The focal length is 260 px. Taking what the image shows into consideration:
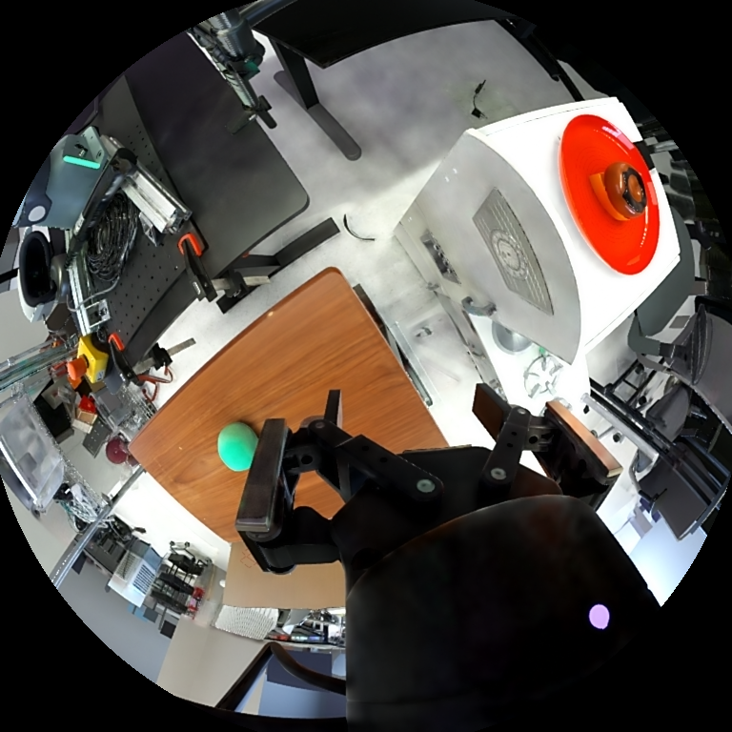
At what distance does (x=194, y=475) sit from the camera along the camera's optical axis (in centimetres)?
40.5

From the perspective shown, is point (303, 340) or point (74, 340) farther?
point (74, 340)

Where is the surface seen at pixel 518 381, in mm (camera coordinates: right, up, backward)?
(427, -44, -648)

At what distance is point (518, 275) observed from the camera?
240mm

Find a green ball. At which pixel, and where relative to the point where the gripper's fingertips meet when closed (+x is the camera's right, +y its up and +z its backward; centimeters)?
[238,437], offset (-19.7, -7.8, -14.0)

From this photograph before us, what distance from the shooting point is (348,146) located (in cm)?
74.8

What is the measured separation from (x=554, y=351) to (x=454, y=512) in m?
0.271

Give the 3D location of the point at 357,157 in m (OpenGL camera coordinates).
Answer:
(-0.031, 0.788, -0.778)

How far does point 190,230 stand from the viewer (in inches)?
11.07

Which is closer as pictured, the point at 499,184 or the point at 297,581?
the point at 499,184

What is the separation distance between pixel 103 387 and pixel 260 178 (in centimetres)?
156.3

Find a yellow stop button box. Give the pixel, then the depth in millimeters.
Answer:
(88,361), 308 millimeters

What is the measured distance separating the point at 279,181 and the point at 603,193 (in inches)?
14.99

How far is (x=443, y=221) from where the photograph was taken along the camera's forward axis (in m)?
0.349

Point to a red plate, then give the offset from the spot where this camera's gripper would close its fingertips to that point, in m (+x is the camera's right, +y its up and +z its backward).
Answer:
(618, 245), offset (0.253, 0.151, 0.001)

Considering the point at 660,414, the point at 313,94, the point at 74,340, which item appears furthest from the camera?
the point at 660,414

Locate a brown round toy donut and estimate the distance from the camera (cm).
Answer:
(610, 195), 13.6 cm

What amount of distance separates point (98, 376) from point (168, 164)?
422 millimetres

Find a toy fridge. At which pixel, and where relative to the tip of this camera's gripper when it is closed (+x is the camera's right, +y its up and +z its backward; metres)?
(510, 217), offset (0.102, 0.150, -0.010)

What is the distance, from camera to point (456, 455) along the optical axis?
9.4 cm

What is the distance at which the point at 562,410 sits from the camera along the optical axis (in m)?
0.106

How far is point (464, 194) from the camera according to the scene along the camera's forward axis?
234 millimetres
